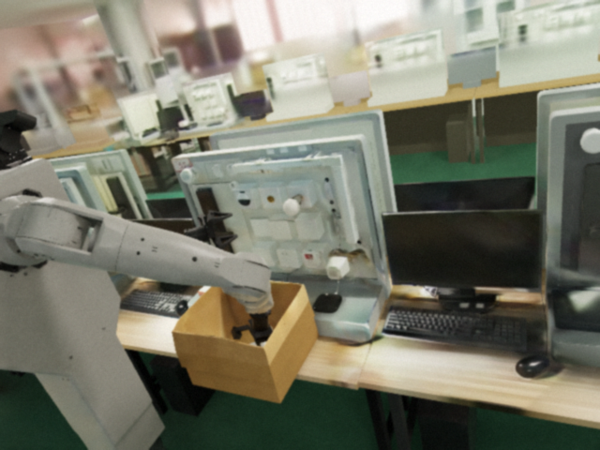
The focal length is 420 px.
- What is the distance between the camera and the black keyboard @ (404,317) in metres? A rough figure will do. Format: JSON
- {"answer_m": 1.5}
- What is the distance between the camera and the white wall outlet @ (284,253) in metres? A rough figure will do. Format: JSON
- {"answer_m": 1.7}
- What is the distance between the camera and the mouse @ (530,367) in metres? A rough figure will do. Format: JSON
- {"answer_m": 1.2}
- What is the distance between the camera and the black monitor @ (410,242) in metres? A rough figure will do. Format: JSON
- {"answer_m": 1.5}
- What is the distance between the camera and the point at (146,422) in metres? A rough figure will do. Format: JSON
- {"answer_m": 1.2}
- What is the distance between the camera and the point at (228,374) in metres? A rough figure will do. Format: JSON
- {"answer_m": 1.3}
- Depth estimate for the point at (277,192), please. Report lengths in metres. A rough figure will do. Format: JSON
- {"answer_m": 1.6}
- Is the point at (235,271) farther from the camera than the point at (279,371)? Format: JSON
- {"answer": false}
